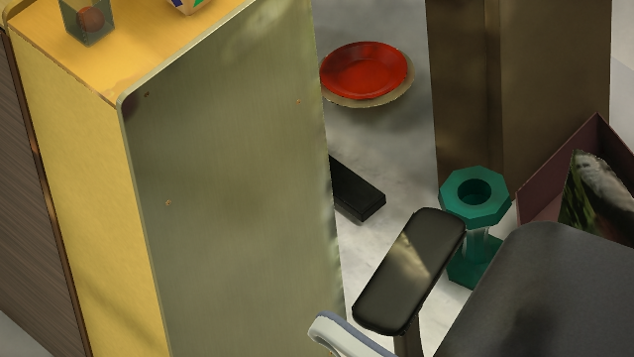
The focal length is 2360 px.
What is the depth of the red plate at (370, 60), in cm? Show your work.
True size ~ 17.9 cm
Edges: (320, 70), (407, 70)
Size in the image = 407 - 320 = 87 px
Depth = focal length * true size / size in the image = 2360 * 17.9 / 87 = 485.6 cm
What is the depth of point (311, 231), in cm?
407.5
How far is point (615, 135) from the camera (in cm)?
457.0
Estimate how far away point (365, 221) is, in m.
4.614
